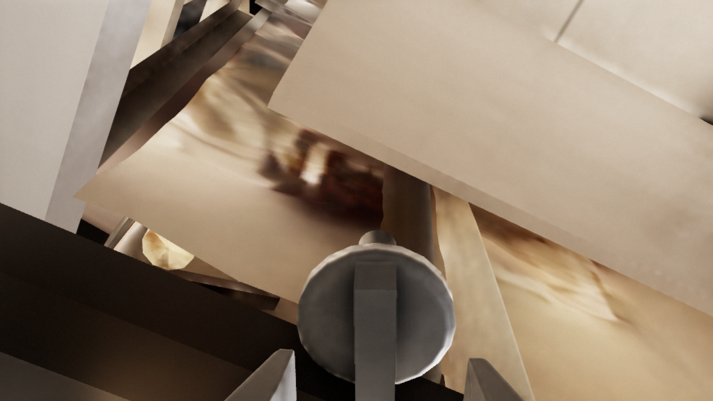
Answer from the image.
### Calculate the distance from the spot at (335, 340) to the spot at (356, 387). Give it in mm. Write numbers in words.
eleven millimetres

### Say the depth of the stove knob at (381, 319). Give it in mm. Write numbers in words.
one hundred eighteen millimetres

### Camera distance of the spot at (277, 381), in mm? Write numbers in words.
ninety-five millimetres

